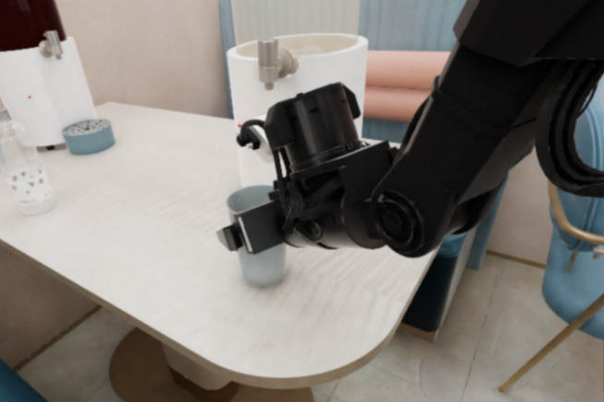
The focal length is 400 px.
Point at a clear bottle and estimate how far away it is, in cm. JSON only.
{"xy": [5, 149], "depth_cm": 65.0}
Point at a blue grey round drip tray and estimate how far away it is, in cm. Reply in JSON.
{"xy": [76, 143], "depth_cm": 93.9}
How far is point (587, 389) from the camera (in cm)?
111.0
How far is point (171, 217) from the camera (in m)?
0.67
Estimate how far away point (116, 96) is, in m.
1.39
